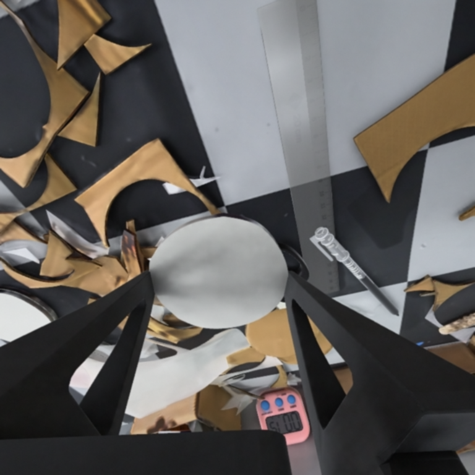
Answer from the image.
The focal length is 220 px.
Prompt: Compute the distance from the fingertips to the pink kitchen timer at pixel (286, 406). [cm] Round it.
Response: roughly 28 cm

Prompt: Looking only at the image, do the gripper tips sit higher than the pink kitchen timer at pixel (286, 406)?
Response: yes

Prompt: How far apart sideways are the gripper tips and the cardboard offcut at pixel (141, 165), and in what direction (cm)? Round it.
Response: 5 cm left

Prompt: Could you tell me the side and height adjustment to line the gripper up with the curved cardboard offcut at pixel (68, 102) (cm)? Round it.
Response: 8 cm left, 8 cm up

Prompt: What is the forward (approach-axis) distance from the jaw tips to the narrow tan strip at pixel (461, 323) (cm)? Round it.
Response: roughly 5 cm

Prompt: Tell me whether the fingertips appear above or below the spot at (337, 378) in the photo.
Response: above

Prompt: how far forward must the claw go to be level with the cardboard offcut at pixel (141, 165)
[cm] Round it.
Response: roughly 6 cm

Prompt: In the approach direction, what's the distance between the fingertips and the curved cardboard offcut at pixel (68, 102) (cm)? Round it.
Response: roughly 6 cm

